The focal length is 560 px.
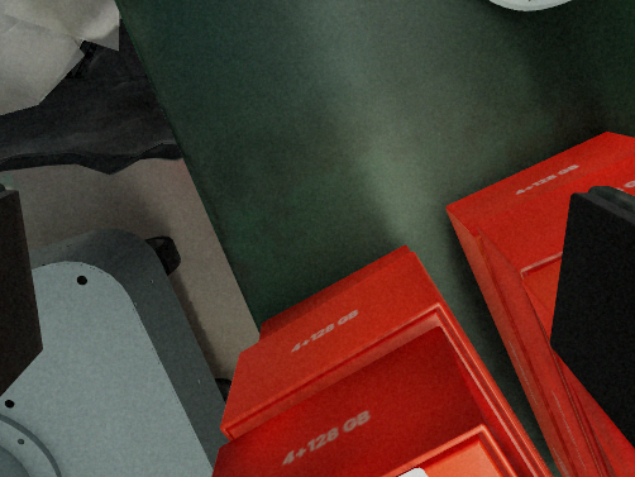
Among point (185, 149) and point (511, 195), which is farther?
point (185, 149)

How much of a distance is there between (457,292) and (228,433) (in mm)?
154

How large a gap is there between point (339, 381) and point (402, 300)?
37 millimetres

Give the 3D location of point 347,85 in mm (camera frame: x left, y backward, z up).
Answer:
(-15, -271, 75)

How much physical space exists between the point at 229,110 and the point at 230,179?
0.111 feet

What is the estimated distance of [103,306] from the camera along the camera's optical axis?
69.2 cm

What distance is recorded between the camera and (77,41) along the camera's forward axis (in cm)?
46.0

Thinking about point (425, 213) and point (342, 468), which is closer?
point (342, 468)

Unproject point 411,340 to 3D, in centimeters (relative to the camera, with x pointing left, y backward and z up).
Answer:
(-3.2, -18.9, -3.4)

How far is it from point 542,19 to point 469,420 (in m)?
0.206

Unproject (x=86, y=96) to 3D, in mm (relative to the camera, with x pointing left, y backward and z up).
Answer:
(264, -644, 162)

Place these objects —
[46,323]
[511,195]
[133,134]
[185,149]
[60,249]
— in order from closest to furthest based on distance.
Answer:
[511,195] < [185,149] < [133,134] < [46,323] < [60,249]

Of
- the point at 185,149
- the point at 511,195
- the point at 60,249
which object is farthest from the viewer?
the point at 60,249

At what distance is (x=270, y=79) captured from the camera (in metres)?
0.270

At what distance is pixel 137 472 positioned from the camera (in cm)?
76.4

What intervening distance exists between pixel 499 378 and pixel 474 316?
0.043 metres

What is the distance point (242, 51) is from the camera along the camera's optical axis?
266mm

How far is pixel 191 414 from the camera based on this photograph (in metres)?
0.755

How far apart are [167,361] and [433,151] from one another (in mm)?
558

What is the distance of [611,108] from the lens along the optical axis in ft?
0.906

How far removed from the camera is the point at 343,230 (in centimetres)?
29.3

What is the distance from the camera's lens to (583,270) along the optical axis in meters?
0.086

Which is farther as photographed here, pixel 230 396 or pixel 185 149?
pixel 185 149
